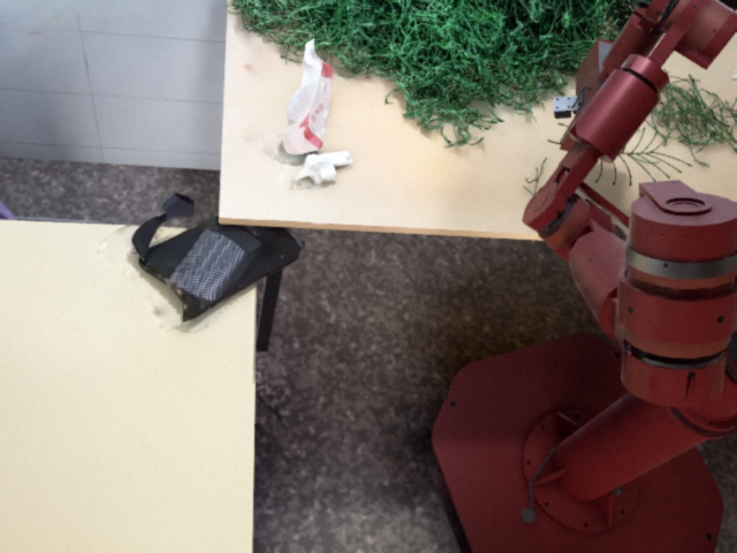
How much further away from here is the spot at pixel (257, 114) than the spot at pixel (595, 207)? Report lengths in cm.
26.3cm
how far away is the black bag at pixel (197, 281) from the spot at pixel (328, 335)
Report lengths in cm.
86.7cm
depth check: the spot at pixel (689, 419) beyond the spot at pixel (599, 199)? (yes/no)
Yes
